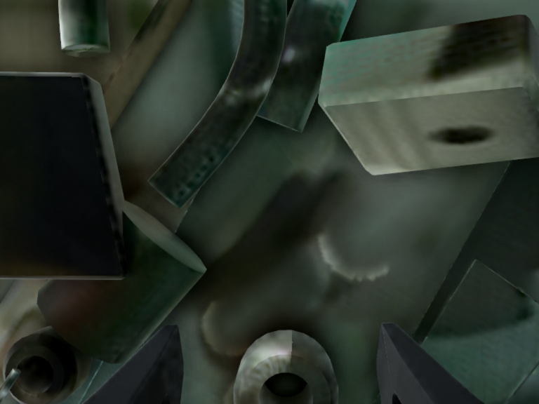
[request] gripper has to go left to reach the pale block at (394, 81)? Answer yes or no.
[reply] no
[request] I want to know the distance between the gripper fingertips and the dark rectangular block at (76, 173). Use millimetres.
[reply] Distance is 58 mm.
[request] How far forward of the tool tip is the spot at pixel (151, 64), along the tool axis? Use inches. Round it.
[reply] It's 2 in.
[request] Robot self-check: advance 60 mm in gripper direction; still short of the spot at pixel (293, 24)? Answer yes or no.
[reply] no
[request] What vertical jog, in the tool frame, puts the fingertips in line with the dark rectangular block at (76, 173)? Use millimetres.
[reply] Go 40 mm up.
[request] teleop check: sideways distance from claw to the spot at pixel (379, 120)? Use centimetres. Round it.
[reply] 2 cm right, more or less.
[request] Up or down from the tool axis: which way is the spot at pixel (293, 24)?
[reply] Go up.
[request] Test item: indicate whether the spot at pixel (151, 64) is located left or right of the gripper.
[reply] From what I can see, left.
